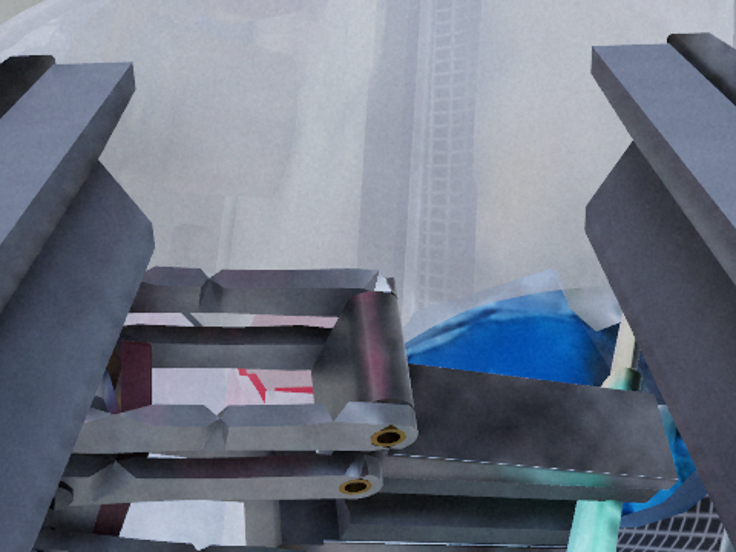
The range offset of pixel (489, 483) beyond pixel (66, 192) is 143 mm.
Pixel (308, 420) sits 191 mm from the camera.
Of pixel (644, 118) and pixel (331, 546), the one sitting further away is pixel (331, 546).
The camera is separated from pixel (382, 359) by 201 mm.
